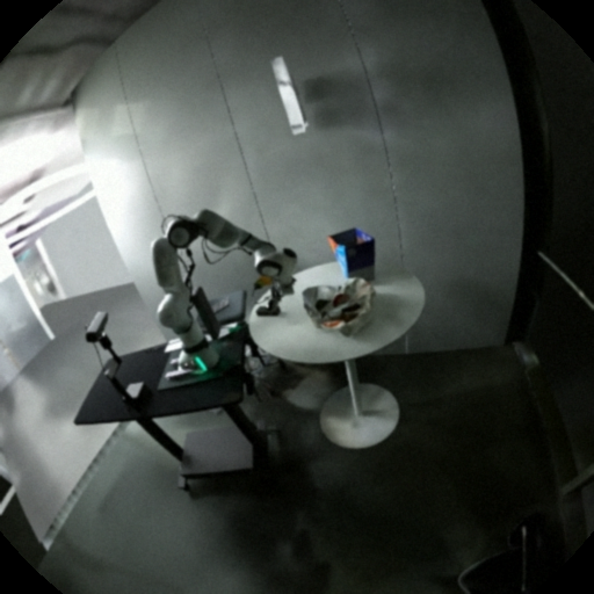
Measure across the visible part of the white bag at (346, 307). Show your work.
Actual size ≈ 28.5 cm
Edge pixels: (308, 316), (373, 302)
Size in the image = sqrt((373 - 308)^2 + (316 - 302)^2) = 66 px
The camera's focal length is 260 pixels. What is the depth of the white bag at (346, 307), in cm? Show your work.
Distance from the camera = focal length * actual size / size in the image = 260 * 28.5 / 66 = 112.3 cm
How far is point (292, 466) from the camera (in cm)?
157.3
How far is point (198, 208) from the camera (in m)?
2.010
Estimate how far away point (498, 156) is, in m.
1.166
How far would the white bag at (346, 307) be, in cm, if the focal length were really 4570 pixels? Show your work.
Distance from the camera = focal length * actual size / size in the image = 4570 * 28.5 / 66 = 1973.4 cm
